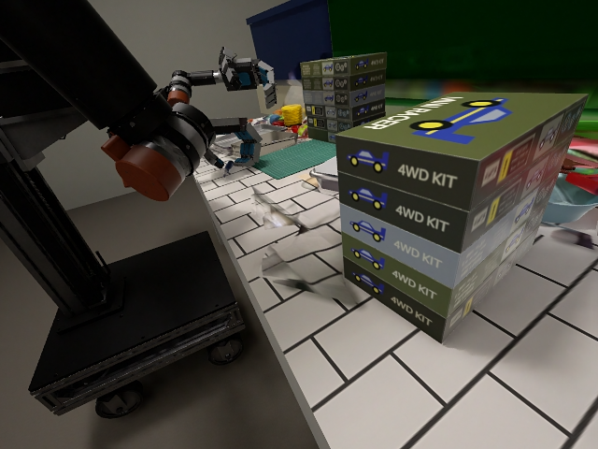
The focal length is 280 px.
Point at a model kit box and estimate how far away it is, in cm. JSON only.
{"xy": [358, 79], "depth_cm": 77.8}
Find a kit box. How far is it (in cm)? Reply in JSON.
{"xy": [393, 242], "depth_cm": 29.0}
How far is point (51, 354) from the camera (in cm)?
81.2
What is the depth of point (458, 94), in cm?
38.1
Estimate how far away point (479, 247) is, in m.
0.257
